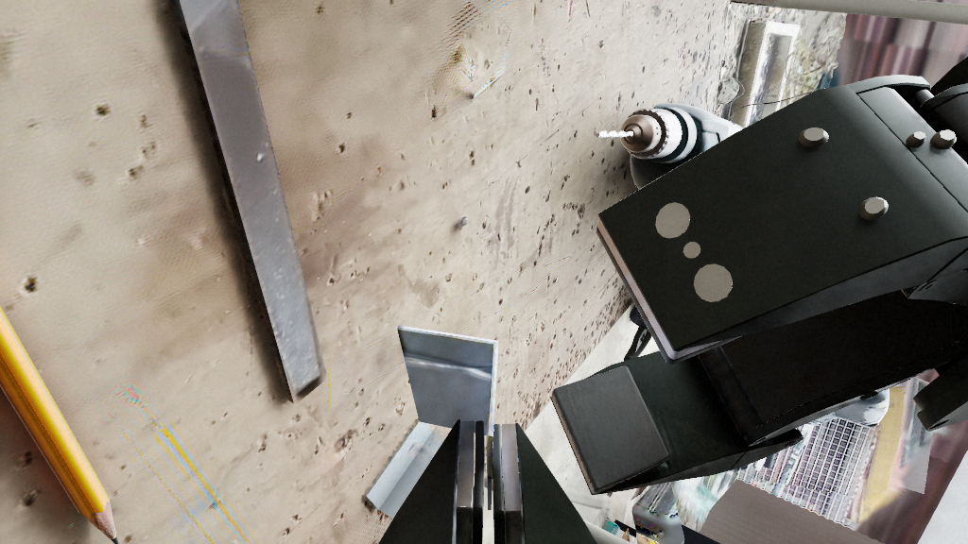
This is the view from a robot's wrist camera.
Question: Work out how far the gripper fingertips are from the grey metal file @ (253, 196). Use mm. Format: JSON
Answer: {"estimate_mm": 118}

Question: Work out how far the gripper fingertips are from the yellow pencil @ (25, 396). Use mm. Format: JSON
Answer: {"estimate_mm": 115}

